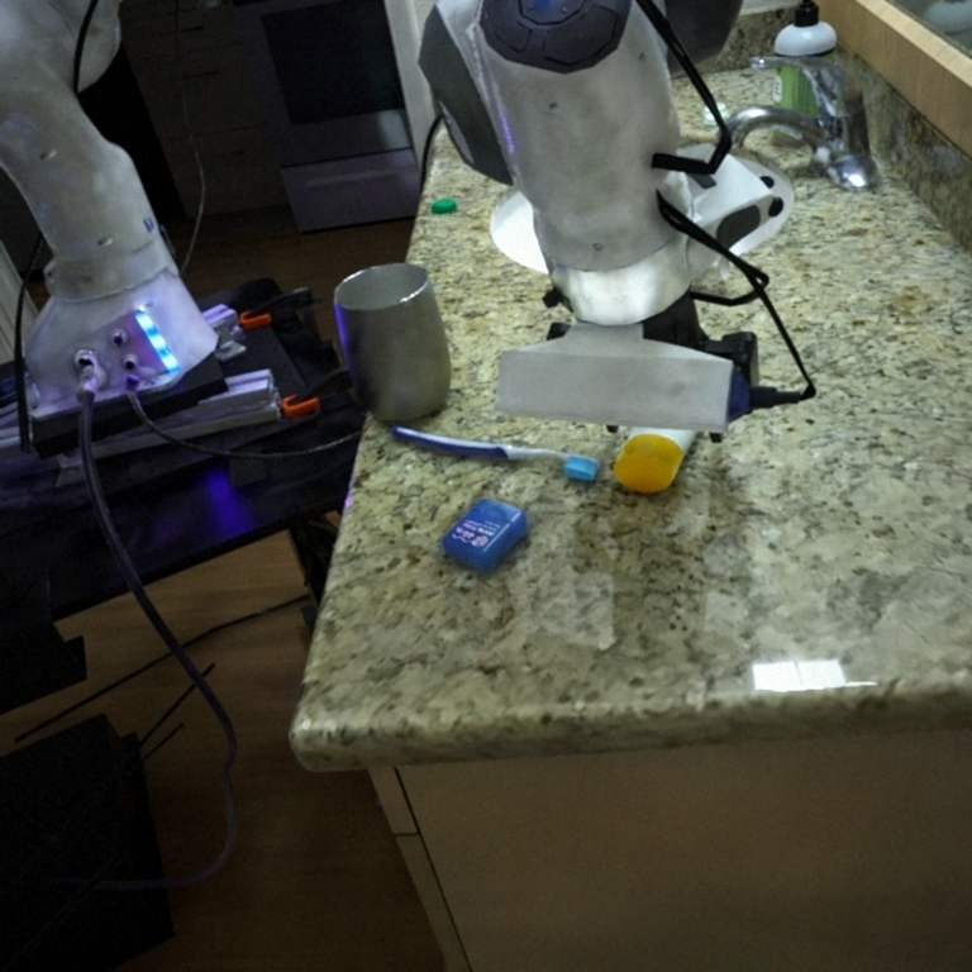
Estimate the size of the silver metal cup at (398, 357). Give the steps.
True size ≈ 13.0 cm
Edge pixels: (375, 266), (413, 417)
Size in pixels = √((413 − 375)² + (417 − 266)²) = 156 px
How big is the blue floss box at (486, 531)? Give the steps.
True size ≈ 5.2 cm
Edge pixels: (459, 559), (511, 507)
Size in pixels = √((511 − 459)² + (559 − 507)²) = 74 px
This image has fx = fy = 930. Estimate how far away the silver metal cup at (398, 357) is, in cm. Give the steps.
Depth = focal length × true size ÷ size in pixels = 930 × 13.0 ÷ 156 = 77.5 cm
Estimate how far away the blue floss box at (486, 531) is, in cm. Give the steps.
Depth = focal length × true size ÷ size in pixels = 930 × 5.2 ÷ 74 = 65.4 cm
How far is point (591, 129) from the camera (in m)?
0.418
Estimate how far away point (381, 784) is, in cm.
61.4
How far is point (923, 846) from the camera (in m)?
0.634
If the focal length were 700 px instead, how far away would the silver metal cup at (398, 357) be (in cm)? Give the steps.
Depth = focal length × true size ÷ size in pixels = 700 × 13.0 ÷ 156 = 58.3 cm
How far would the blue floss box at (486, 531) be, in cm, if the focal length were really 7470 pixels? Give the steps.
Depth = focal length × true size ÷ size in pixels = 7470 × 5.2 ÷ 74 = 524.9 cm
